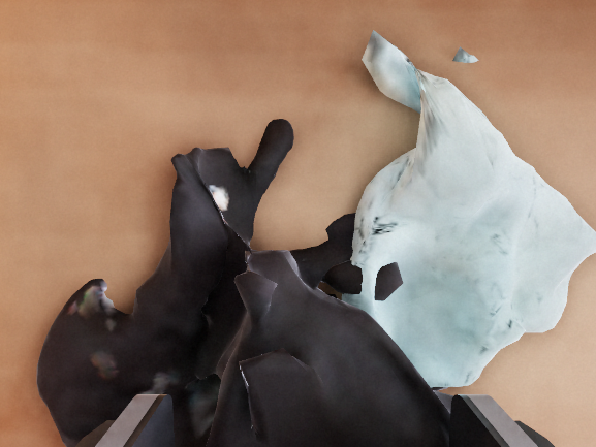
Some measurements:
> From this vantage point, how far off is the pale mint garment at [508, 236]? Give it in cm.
Approximately 10.2 centimeters.
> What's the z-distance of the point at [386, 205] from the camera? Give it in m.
Approximately 0.113 meters.
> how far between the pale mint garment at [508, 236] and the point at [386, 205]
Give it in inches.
Approximately 1.5 inches.
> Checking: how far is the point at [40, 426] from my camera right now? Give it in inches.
Approximately 4.7 inches.
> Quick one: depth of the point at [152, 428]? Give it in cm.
Approximately 6.7 centimeters.
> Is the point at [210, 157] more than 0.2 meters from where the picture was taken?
No.
